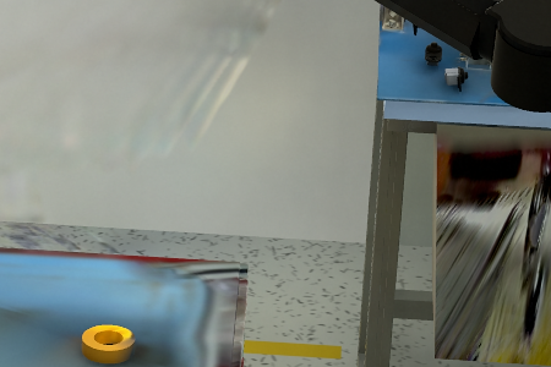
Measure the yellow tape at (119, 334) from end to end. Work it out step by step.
True size ≈ 7.0 cm
Edge pixels: (82, 344), (134, 344)
Apparent size = 134 - 82 = 52 px
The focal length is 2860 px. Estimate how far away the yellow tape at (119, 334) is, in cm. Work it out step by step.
Distance = focal length * true size / apparent size = 2860 * 7.0 / 52 = 385.0 cm
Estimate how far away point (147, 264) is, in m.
4.101
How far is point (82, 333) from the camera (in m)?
3.914
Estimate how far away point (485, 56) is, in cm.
372.8
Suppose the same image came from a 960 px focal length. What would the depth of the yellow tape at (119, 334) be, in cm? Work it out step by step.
Distance = focal length * true size / apparent size = 960 * 7.0 / 52 = 129.2 cm
